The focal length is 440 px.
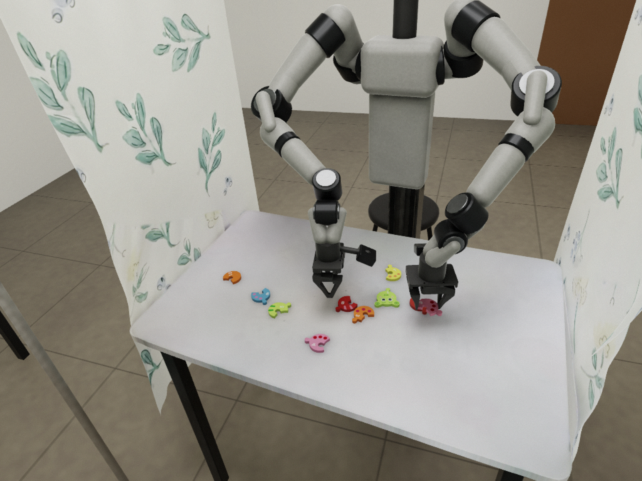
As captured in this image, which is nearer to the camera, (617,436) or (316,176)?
(316,176)

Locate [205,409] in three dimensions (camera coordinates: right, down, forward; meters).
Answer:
(-0.456, 0.666, 1.716)

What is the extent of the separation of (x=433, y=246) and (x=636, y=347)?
59.01 inches

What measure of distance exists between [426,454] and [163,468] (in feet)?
3.030

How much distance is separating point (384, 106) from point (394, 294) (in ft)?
1.664

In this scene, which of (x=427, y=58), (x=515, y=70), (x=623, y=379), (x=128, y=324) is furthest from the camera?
(x=128, y=324)

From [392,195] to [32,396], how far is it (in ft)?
5.546

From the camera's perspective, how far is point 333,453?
60.61 inches

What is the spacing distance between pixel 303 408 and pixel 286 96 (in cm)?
118.1

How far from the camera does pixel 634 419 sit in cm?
157.0

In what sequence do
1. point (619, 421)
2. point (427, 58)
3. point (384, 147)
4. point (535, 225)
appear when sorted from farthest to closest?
point (535, 225) → point (619, 421) → point (384, 147) → point (427, 58)

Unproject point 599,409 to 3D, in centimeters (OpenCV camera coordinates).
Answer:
(103.1, 62.5, 161.0)

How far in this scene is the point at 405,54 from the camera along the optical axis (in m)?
1.056

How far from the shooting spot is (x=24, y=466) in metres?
1.573

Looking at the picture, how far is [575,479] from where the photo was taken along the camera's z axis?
55.77 inches

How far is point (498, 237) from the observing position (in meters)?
2.513

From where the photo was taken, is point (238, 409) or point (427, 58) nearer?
point (427, 58)

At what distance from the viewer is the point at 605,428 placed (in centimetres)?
154.8

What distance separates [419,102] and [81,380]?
1.767m

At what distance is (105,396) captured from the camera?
1.797 meters

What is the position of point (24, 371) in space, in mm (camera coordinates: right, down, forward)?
(-1313, 582, 1929)

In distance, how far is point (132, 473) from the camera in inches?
60.12

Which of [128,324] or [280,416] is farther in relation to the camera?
[128,324]
